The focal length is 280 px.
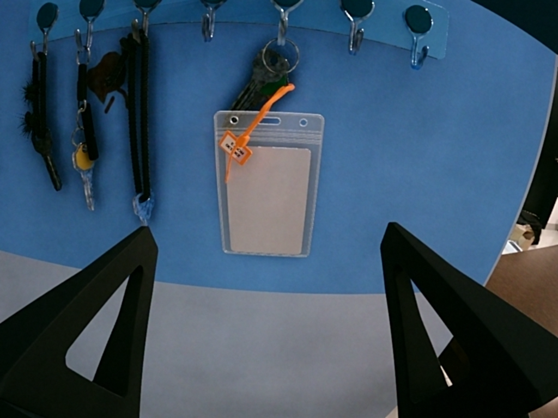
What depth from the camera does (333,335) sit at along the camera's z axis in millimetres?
272

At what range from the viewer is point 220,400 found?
33.6 centimetres

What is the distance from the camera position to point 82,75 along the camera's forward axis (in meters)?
0.141

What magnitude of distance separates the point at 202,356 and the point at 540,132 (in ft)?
1.380

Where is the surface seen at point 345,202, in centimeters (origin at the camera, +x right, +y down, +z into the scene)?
(4.9, -0.5, 20.4)

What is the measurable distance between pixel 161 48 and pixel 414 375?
0.693ft

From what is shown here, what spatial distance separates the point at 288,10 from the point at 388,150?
0.116m

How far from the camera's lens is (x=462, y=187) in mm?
202

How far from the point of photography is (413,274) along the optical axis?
0.248ft

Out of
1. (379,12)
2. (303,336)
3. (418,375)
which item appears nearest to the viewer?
(418,375)

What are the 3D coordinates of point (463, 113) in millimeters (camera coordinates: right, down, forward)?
(139, -72, 175)

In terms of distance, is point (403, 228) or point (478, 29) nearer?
point (403, 228)

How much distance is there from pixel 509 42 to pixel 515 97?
4.8 cm

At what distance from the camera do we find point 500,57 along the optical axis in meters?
0.153

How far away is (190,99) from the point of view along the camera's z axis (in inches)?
6.58

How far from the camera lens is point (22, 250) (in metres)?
0.214

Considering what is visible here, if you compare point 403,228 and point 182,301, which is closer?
point 403,228
